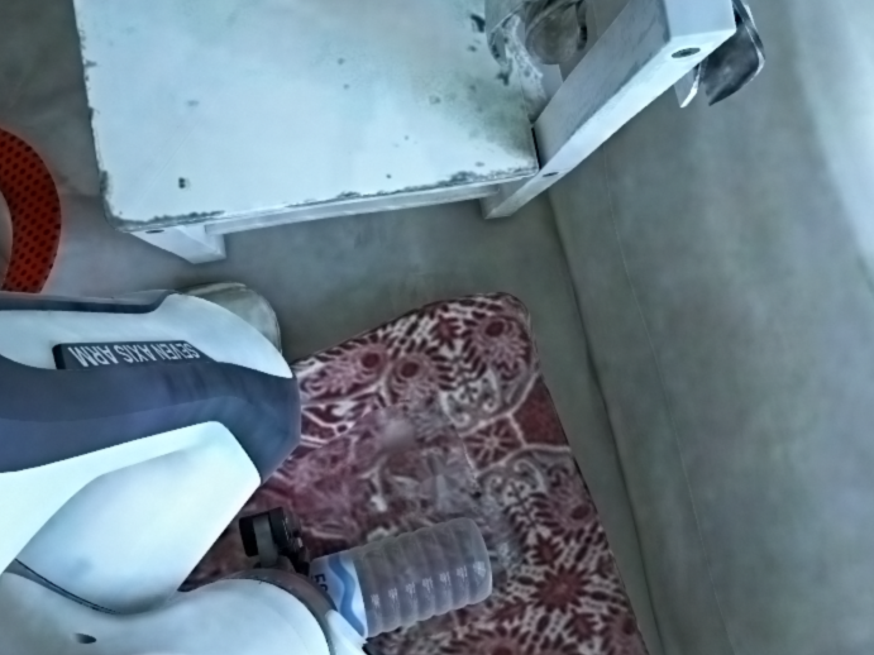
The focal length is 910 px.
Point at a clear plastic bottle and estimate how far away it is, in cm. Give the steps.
Location: (448, 567)
Opposite edges: (392, 536), (416, 620)
Span in pixels = sqrt((416 - 392)**2 + (620 - 536)**2) = 87 px
Actual span ~ 6.0 cm
Depth = focal length * actual span / span in pixels = 910 * 6.0 / 87 = 62.8 cm
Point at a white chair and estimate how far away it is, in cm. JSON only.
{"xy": [286, 60], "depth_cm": 55.5}
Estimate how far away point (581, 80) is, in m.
0.455
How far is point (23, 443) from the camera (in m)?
0.205
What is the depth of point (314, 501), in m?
0.668
